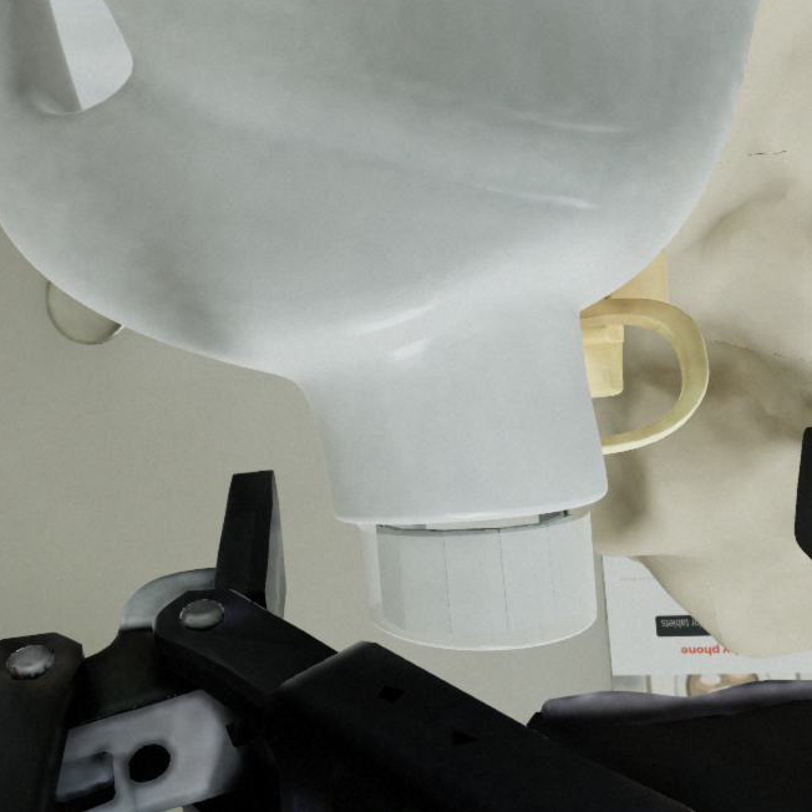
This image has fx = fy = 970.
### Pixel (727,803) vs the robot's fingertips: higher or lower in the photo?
Pixel (727,803) is lower in the photo.

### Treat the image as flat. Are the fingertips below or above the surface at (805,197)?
The fingertips appear below the surface at (805,197) in the image.

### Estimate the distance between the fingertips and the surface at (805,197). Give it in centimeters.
Around 24.0 cm, I'd say.

